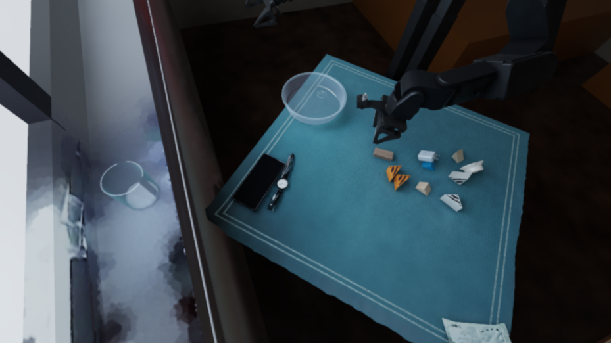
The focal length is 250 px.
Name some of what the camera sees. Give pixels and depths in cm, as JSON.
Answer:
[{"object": "drinking glass", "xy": [139, 196], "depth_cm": 38.6}, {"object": "wristwatch", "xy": [284, 185], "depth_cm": 73.2}, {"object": "clear plastic bowl", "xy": [323, 91], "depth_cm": 93.0}, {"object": "white sachet", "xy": [489, 341], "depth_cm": 57.1}, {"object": "black phone", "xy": [254, 192], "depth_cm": 71.5}]

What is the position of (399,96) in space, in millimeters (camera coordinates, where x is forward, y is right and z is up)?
(601, 222, 178)

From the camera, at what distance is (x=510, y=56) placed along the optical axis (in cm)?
58.4

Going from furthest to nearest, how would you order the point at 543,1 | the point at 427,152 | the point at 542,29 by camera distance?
1. the point at 427,152
2. the point at 542,29
3. the point at 543,1

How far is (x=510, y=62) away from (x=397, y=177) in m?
0.367

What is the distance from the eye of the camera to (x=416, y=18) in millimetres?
960

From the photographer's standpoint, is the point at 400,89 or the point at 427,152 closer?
the point at 400,89

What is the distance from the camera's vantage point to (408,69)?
3.575ft

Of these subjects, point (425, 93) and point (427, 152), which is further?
point (427, 152)

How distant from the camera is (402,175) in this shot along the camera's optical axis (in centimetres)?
74.9

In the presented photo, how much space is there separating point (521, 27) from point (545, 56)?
9.7 centimetres

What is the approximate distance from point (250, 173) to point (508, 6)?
2.509 feet

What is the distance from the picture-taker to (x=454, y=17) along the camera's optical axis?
0.891 metres

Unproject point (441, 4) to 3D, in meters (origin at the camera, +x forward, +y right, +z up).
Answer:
(0.856, 0.459, 0.568)

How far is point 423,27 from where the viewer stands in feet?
3.290

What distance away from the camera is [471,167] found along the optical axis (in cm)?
76.2

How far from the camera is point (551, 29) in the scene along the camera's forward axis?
574 millimetres

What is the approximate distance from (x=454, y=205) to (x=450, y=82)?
14.29 inches
